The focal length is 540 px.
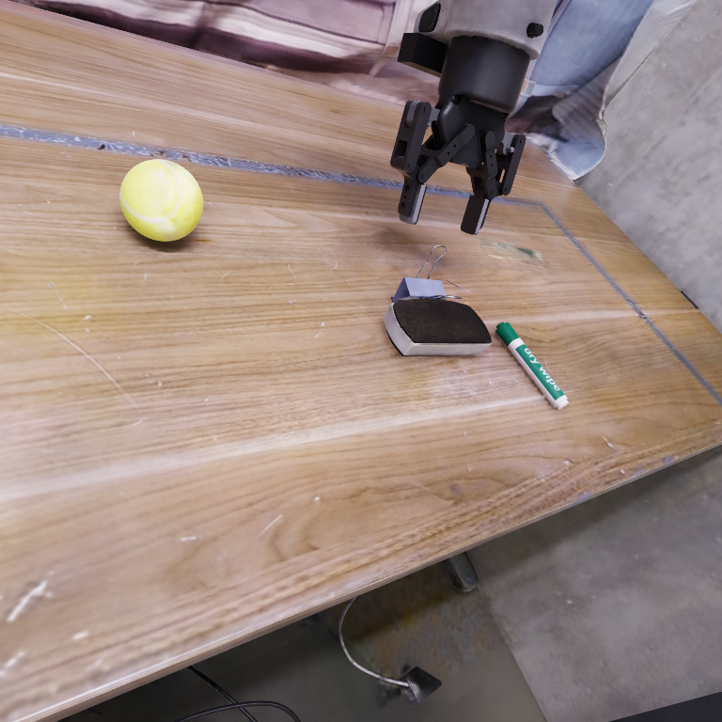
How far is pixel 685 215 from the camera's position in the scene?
99.9 centimetres

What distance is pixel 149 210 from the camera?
0.430 m

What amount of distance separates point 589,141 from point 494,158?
2.355 ft

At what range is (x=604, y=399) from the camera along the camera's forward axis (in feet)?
2.094

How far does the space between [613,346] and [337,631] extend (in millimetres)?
877

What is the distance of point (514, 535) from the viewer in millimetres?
1341

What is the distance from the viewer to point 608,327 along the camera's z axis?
0.770 metres

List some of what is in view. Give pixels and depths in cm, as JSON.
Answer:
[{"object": "grey paper clamp", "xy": [433, 287], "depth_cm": 57.2}, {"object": "green marker pen", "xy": [520, 350], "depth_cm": 59.7}, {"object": "whiteboard eraser", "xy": [455, 321], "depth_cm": 55.1}, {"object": "yellow tennis ball", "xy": [156, 202], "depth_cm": 42.8}]

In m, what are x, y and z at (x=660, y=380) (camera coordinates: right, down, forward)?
(0.405, 0.026, 0.734)

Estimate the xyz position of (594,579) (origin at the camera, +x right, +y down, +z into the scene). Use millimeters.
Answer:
(506, 473, 1175)

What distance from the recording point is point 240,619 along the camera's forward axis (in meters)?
0.306

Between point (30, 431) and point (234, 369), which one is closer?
point (30, 431)

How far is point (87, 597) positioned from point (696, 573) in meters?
1.093

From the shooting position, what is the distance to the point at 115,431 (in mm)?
345

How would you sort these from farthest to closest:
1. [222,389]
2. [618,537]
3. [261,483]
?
[618,537] > [222,389] > [261,483]

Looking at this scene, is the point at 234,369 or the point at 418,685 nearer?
the point at 234,369

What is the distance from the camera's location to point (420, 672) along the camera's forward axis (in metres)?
1.193

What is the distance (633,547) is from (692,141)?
31.04 inches
